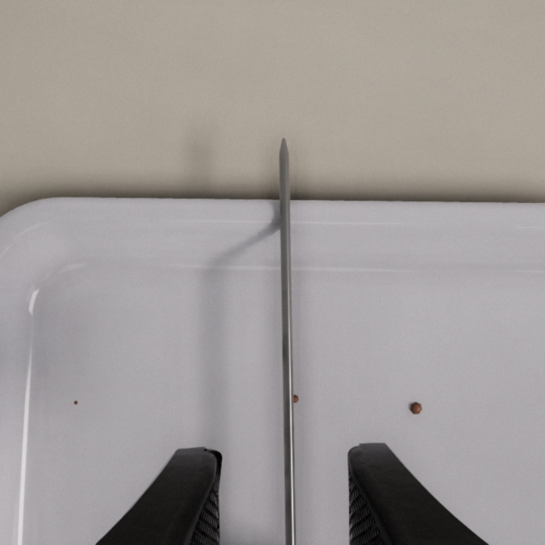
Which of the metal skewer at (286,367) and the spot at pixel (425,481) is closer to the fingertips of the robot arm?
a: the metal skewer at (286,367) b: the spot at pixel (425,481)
a: the metal skewer at (286,367)
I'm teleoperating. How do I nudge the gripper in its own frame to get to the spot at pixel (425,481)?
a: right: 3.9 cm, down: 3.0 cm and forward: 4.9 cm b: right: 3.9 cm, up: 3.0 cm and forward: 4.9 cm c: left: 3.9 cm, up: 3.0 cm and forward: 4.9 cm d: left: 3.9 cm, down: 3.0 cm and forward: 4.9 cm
a: right: 3.9 cm, down: 3.0 cm and forward: 4.9 cm
